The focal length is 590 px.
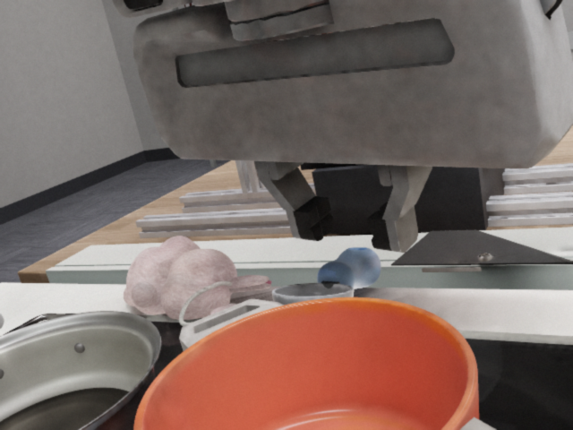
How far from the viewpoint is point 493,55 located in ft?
0.622

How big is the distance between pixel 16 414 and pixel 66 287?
16.2 cm

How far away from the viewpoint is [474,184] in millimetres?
452

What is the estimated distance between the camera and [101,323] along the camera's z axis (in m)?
0.248

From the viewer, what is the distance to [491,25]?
0.186 meters

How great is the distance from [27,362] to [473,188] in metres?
0.335

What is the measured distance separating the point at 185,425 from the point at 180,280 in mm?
134

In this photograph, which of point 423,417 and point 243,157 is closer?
point 423,417

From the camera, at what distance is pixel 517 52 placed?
0.606 ft

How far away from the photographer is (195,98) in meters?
0.287

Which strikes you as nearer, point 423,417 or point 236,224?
point 423,417

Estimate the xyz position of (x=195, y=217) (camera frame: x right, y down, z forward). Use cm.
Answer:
(-9.3, 0.2, 60.7)

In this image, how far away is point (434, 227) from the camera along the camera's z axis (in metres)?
0.480

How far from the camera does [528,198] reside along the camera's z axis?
0.462 meters

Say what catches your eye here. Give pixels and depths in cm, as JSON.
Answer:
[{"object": "pink plush animal", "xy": [190, 290], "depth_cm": 29.2}]

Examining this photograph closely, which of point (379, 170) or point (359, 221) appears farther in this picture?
point (359, 221)

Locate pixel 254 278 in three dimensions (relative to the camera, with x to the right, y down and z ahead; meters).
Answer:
(-0.016, 0.031, 0.295)
